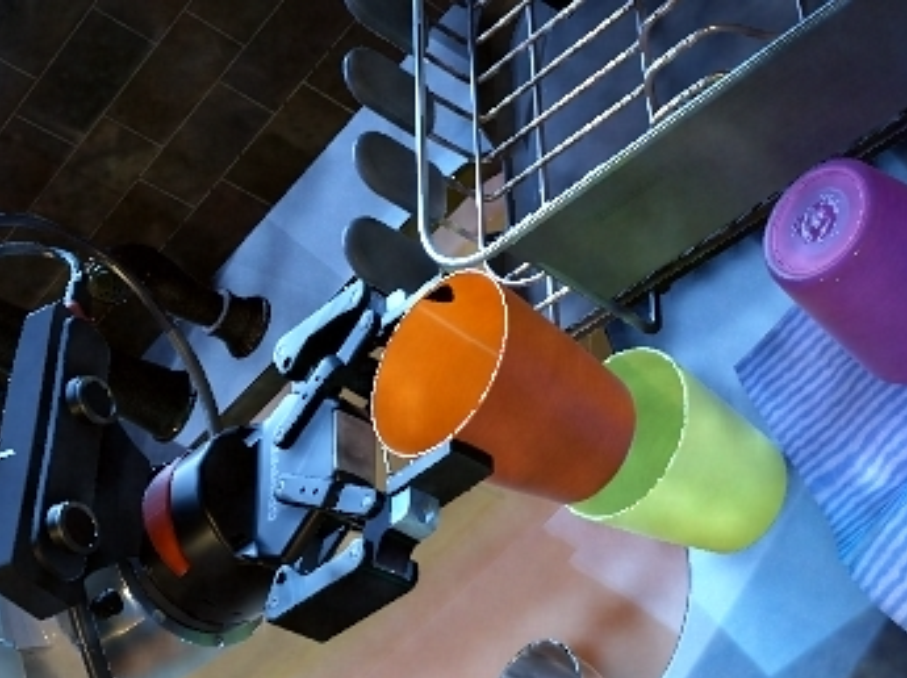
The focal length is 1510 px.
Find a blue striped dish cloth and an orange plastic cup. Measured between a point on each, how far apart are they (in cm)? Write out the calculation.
Blue striped dish cloth: pixel (903, 479), depth ≈ 61.5 cm
Orange plastic cup: pixel (429, 377), depth ≈ 60.4 cm
Difference across the image ≈ 19.7 cm
Depth difference = 61.5 − 60.4 = 1.1 cm
Straight-line distance = √(difference across the image² + depth difference²) = √(19.7² + 1.1²) = 19.7 cm
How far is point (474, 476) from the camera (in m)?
0.551
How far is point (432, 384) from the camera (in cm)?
60.5
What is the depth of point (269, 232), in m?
1.104
